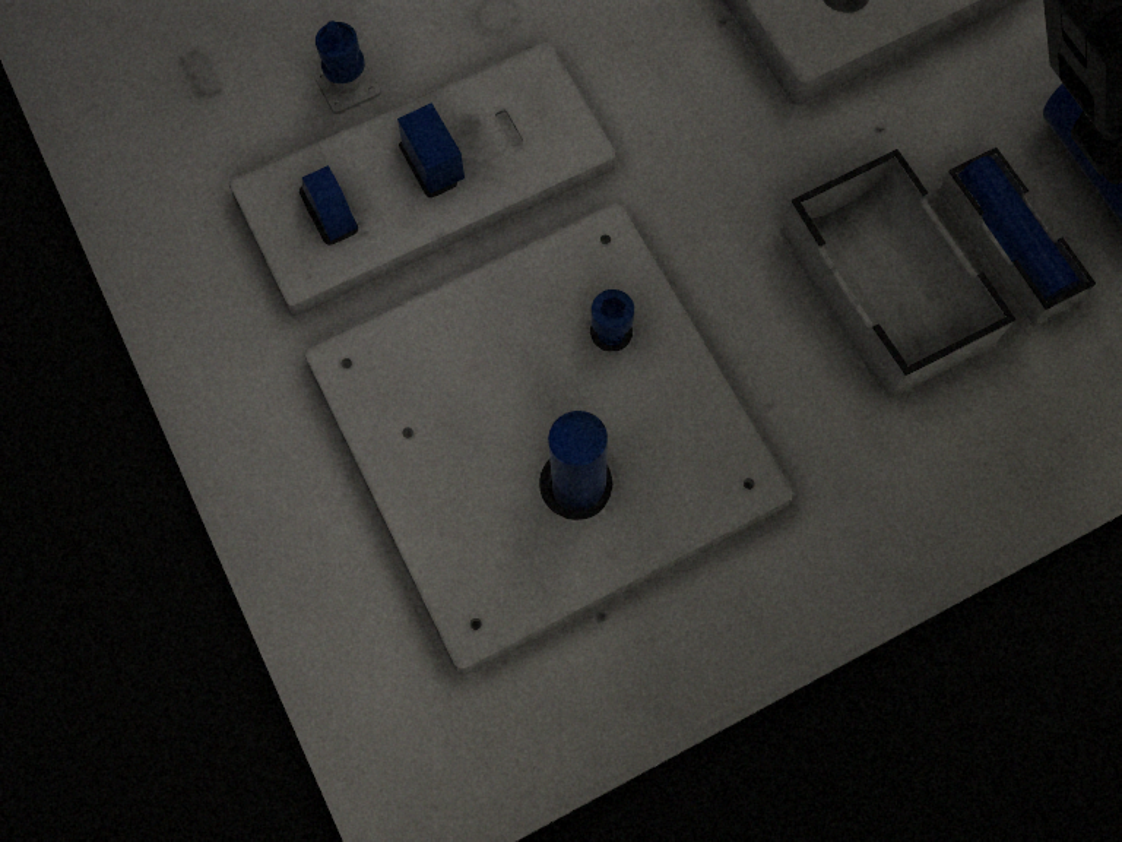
The small blue cylinder located at (615, 315) has a depth from the camera of 390 mm.
Physically, the blue irregular block located at (444, 157) is about 25 mm in length.
The z-distance from the camera to the thin blue rod located at (983, 189) is 411 mm.
In this image, the depth of the blue tapered block located at (326, 183) is roughly 404 mm.
Between the blue irregular block located at (444, 157) and the blue short rod located at (573, 453), the lens is nearest to the blue short rod.
